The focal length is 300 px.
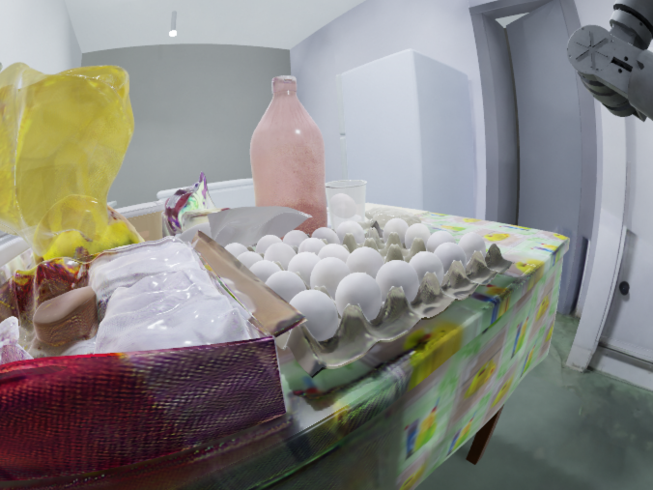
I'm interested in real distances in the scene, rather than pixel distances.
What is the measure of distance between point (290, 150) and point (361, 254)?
0.773ft

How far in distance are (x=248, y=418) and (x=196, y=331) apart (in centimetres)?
6.2

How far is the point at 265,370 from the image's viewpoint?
151 mm

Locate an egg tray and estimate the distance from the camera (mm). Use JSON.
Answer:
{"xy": [432, 296], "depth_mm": 268}

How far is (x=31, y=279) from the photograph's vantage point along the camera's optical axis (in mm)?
231

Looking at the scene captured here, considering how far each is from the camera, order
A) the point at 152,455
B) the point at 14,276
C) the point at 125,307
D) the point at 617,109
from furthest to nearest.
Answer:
the point at 617,109 > the point at 14,276 > the point at 125,307 > the point at 152,455

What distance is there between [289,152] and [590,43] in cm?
46.3

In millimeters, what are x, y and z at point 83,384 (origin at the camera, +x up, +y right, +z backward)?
(-62, -109, -91)

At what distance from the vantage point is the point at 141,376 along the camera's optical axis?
0.108 meters

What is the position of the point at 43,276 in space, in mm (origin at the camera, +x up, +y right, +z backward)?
(-36, -322, -228)

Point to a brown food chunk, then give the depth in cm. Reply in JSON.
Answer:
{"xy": [82, 308], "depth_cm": 20.8}

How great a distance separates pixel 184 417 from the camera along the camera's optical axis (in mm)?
128

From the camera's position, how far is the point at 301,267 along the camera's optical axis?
314mm

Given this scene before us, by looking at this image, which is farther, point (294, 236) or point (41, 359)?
point (294, 236)

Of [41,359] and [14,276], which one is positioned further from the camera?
[14,276]

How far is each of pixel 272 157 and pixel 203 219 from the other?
0.175 m

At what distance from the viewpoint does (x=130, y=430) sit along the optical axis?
11.1 cm

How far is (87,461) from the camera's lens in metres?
0.098

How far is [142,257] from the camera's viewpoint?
0.282m
